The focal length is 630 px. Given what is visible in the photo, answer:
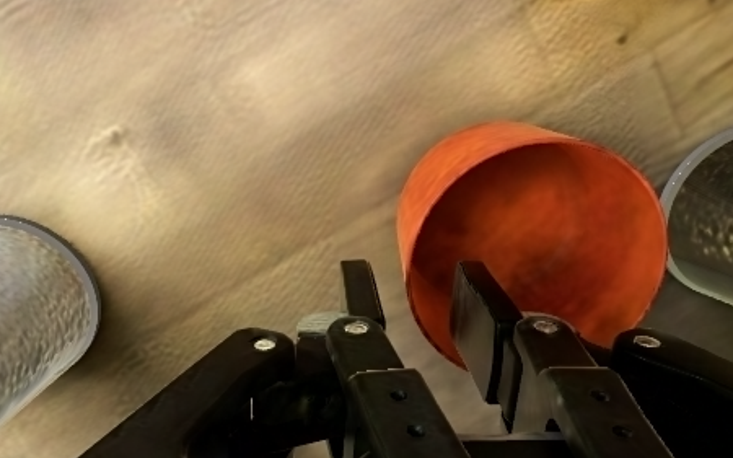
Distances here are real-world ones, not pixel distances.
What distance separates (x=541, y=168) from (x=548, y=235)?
0.97 inches

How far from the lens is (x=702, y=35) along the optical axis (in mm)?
212

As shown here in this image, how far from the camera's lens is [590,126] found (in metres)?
0.22

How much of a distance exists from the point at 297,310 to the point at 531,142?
10.8cm

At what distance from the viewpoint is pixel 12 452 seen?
0.24 meters

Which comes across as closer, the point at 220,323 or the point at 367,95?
the point at 367,95

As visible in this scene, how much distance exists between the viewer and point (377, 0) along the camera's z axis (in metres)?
0.20

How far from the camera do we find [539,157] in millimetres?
218

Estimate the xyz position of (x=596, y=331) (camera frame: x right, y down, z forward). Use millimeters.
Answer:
(70, 31, 195)

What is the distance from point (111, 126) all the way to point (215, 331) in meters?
0.08

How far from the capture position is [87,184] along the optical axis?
8.23 inches

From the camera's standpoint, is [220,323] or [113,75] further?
[220,323]

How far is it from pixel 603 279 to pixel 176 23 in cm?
15.5

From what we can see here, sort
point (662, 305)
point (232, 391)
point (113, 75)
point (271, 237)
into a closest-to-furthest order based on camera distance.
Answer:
point (232, 391), point (113, 75), point (271, 237), point (662, 305)

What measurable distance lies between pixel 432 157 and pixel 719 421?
109 mm

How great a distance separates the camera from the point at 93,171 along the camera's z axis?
8.19 inches

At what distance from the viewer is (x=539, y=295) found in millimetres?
224

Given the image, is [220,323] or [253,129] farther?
[220,323]

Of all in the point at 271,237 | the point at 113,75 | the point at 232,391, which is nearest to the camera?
the point at 232,391

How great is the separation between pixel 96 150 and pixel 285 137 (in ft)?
0.20

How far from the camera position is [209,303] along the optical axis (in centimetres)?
22.7

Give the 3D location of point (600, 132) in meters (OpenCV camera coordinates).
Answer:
(0.078, -0.032, 0.219)

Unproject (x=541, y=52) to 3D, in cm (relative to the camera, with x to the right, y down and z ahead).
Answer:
(5.6, -5.6, 20.9)
